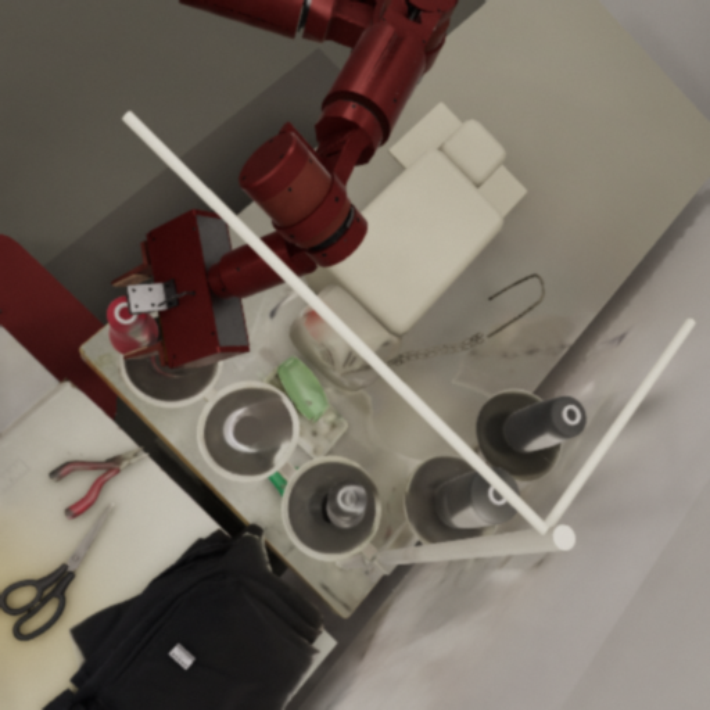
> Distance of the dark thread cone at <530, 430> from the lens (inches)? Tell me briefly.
Somewhere near 34.4 in.
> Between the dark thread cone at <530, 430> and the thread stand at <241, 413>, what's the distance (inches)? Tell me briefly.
It's about 13.8 in.
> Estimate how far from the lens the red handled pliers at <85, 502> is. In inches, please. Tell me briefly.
Looks like 36.5 in.
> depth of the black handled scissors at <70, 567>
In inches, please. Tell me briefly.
36.0 in or so.
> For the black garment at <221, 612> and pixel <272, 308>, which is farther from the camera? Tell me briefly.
It's pixel <272, 308>.
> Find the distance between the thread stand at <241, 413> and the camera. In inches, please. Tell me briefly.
Around 34.7 in.
